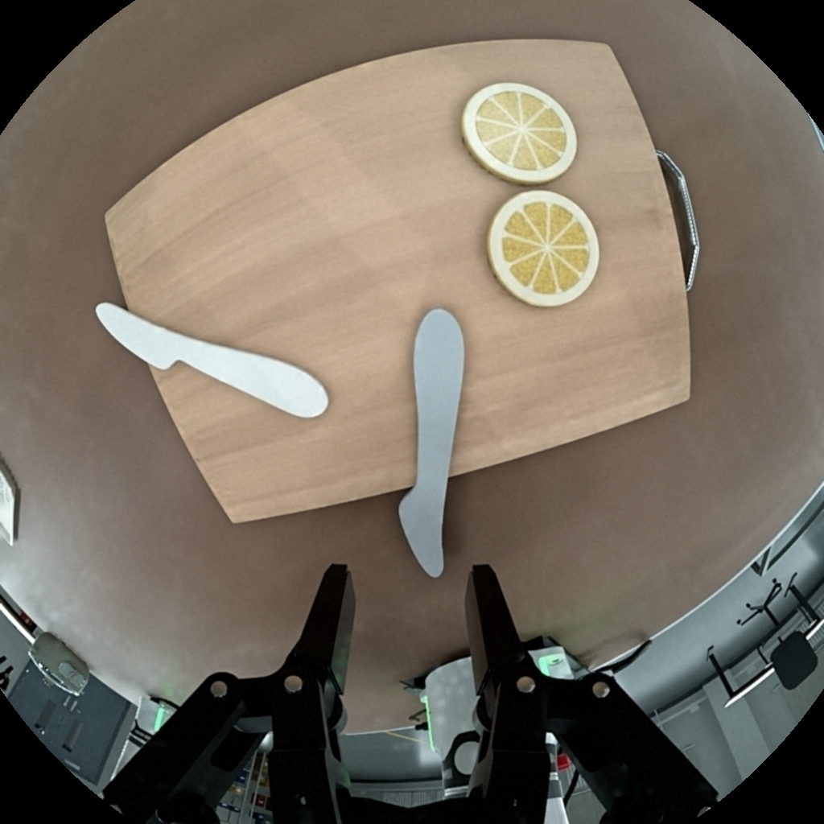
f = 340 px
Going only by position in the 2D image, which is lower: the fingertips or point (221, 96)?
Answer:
the fingertips
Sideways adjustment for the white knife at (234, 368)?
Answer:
left by 9.6cm
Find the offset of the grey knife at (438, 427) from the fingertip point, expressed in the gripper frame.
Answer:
right by 1.4cm, up by 1.9cm and forward by 8.7cm
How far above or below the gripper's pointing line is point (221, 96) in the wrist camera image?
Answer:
up by 22.6cm
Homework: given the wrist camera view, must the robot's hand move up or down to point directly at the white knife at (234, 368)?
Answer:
up
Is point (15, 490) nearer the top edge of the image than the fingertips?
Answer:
yes
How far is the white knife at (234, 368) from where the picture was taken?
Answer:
16.8cm
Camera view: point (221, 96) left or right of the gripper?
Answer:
left
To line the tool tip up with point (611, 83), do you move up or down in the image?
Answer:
up
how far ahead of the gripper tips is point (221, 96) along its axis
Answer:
10.6cm
